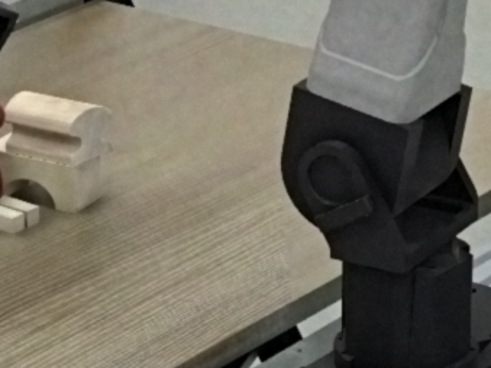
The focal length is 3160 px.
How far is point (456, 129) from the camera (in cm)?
150.5
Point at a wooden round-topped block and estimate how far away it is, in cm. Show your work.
Position in the image: (32, 122)
Endpoints: (52, 162), (64, 98)
Apparent size = sqrt((64 - 52)^2 + (162 - 98)^2) = 65 px
Physical size: about 3.7 cm
Depth = focal length * physical size / apparent size = 3160 * 3.7 / 65 = 179.9 cm
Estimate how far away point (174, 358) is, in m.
1.593
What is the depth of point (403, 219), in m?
1.523
